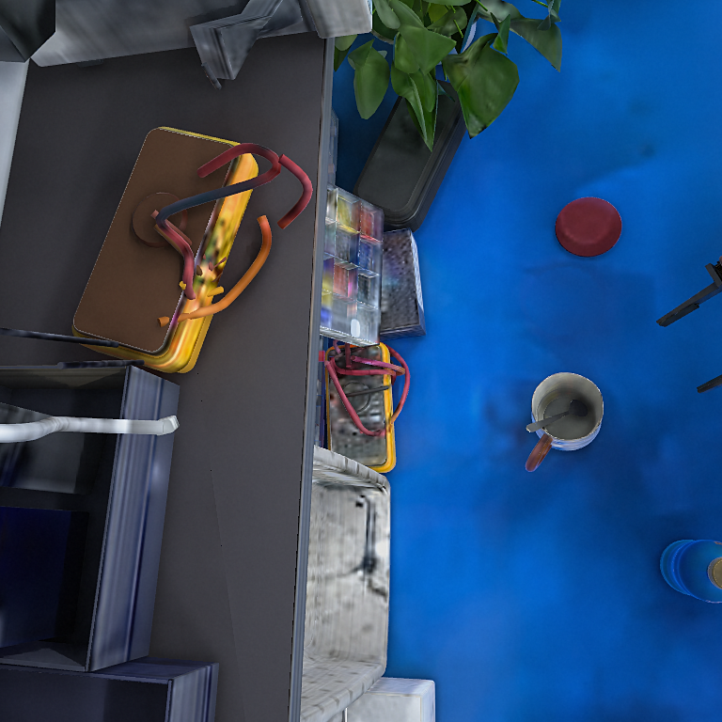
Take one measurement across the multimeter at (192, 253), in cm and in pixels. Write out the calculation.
True size ≈ 16.8 cm
Endpoints: (147, 367), (237, 142)
Apparent size = √((237 − 147)² + (367 − 142)²) = 242 px
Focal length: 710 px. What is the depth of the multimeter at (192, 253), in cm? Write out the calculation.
Depth = focal length × true size ÷ apparent size = 710 × 16.8 ÷ 242 = 49.3 cm
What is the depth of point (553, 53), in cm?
92.4
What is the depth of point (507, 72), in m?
0.896
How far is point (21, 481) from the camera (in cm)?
45.6
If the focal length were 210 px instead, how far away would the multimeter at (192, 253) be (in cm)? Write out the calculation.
Depth = focal length × true size ÷ apparent size = 210 × 16.8 ÷ 242 = 14.6 cm
